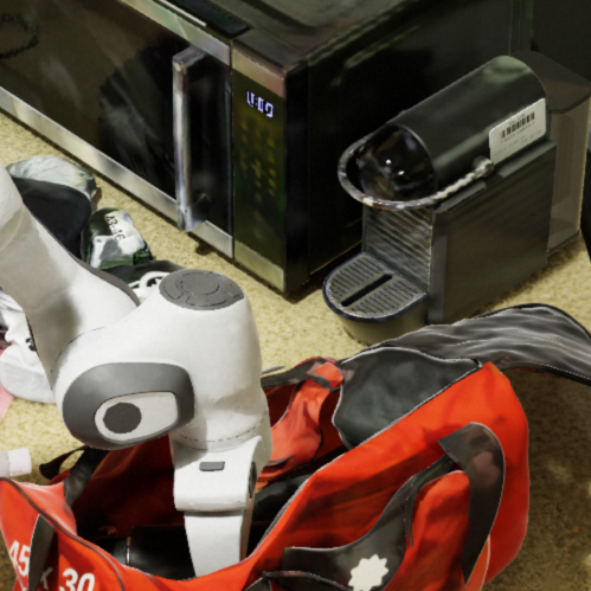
Tell me the distance from the viewpoint to pixel [130, 277]. (in m) Round it.
3.0m from the camera.

At what distance from the camera does the black coffee machine at [508, 146] appear? (in m) Round it.
Roughly 2.9m.

what is the distance from camera to pixel [348, 10] minus the distance to pixel [233, 301]
(in m) Round it.
The gap is 0.4m.

What depth would a depth sensor at the camera report for pixel [304, 321]? (in m) Round it.
Roughly 3.0m.

